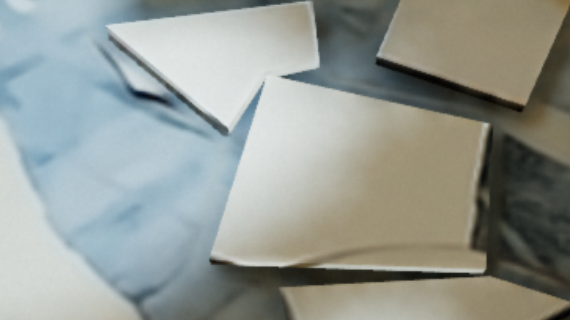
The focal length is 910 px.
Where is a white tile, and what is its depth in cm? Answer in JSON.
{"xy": [188, 54], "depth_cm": 21.2}
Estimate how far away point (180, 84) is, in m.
0.209
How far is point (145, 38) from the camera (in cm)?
21.4
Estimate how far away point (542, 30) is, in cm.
21.5
